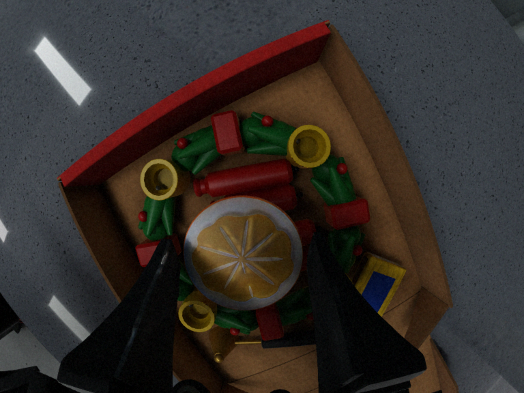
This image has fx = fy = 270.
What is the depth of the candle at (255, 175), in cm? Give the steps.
Real span: about 6.5 cm
Edges: (193, 187), (298, 168)
Span in the image = sqrt((298 - 193)^2 + (187 - 168)^2) = 107 px
Depth = focal length * real span / span in the image = 270 * 6.5 / 107 = 16.4 cm
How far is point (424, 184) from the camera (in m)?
0.177
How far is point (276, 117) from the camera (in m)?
0.170
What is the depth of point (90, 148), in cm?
17.5
